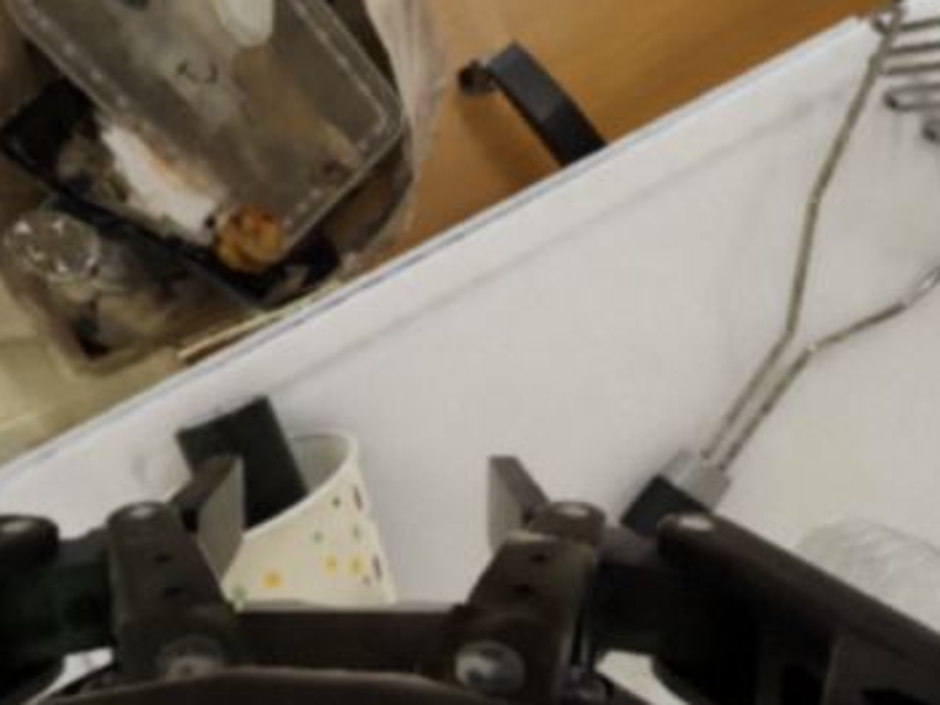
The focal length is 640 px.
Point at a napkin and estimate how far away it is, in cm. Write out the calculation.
Pixel: (132, 180)
Endpoints: (85, 136), (191, 232)
Size in pixels = sqrt((191 - 85)^2 + (232 - 136)^2) = 143 px
Real size ≈ 10.1 cm
Distance = focal length * real size / size in pixels = 640 * 10.1 / 143 = 45.2 cm
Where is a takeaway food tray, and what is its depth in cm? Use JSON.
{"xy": [25, 126], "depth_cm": 39.9}
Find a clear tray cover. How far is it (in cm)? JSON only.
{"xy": [193, 129], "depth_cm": 45.5}
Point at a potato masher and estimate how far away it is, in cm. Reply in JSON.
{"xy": [709, 482], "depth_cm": 25.5}
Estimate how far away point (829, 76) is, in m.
0.276
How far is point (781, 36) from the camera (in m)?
1.282
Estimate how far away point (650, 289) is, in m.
0.276
